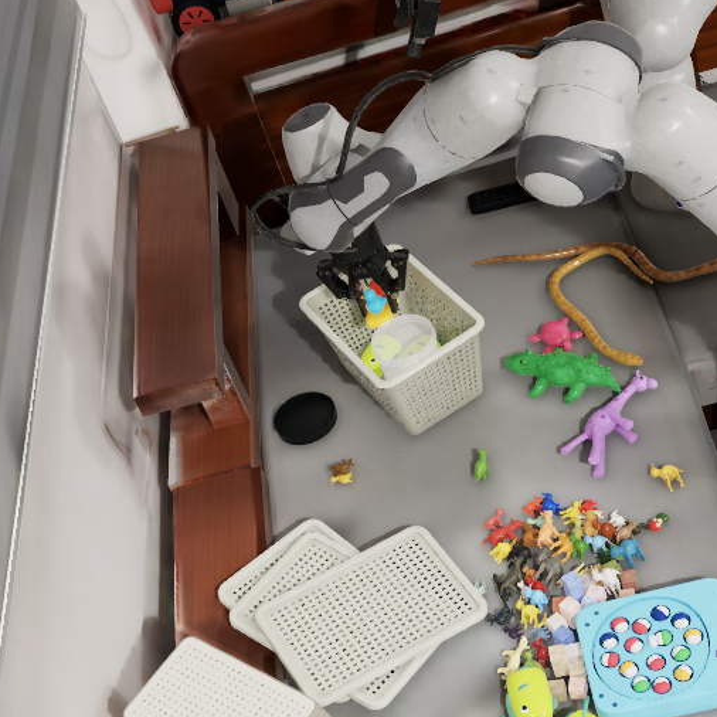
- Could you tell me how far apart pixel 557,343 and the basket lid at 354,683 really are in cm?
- It's about 64 centimeters.
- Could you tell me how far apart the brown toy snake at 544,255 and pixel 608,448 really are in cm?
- It's about 41 centimeters.
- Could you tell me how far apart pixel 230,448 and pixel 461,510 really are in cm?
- It's about 37 centimeters.
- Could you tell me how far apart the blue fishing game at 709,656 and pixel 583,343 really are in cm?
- It's about 61 centimeters.
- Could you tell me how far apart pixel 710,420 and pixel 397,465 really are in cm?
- It's about 48 centimeters.
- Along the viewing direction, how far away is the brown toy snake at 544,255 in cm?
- It's about 242 centimeters away.
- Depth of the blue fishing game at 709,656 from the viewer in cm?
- 181 centimeters.
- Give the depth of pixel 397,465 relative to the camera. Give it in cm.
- Roughly 221 centimeters from the viewpoint.
